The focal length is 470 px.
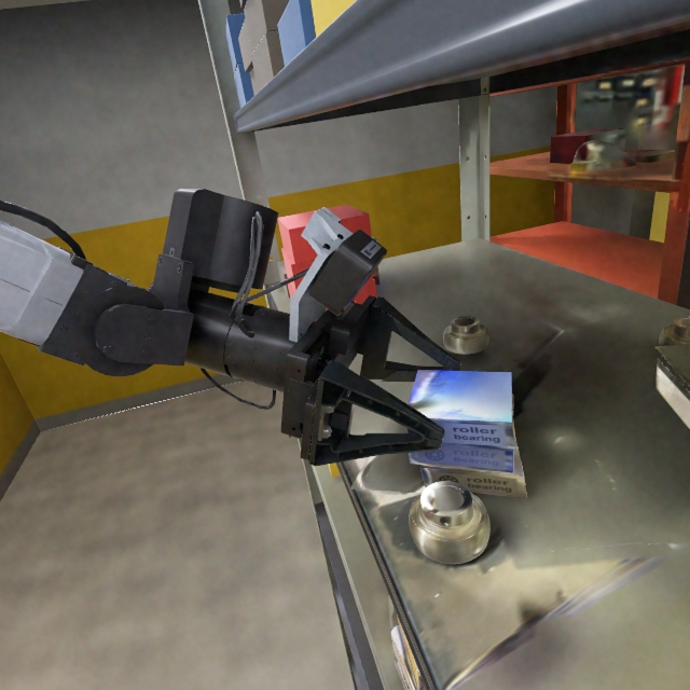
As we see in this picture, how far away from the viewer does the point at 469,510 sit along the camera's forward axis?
0.877 feet

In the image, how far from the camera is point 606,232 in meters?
1.794

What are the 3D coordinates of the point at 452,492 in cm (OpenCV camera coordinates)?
(6.5, 8.9, 28.6)

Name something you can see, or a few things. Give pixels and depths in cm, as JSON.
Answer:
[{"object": "roller bearing box", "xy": [444, 394], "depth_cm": 32.1}, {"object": "steel bearing", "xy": [453, 514], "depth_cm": 26.3}]

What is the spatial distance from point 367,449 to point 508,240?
69.75 inches

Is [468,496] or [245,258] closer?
[468,496]

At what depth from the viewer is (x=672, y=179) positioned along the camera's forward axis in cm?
105.8

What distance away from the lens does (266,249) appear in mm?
344

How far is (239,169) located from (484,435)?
62.4cm

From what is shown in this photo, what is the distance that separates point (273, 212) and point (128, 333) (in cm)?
13.0

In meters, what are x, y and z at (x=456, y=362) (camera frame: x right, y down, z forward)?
(0.084, 0.013, 0.353)

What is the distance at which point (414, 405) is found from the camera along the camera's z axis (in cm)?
31.2

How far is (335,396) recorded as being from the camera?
0.281 m

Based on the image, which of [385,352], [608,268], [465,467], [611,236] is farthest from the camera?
[611,236]

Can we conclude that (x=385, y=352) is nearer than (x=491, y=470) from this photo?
No

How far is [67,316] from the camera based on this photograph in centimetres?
26.6

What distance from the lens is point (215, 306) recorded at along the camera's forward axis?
1.110ft

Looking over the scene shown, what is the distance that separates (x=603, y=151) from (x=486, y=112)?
2.570ft
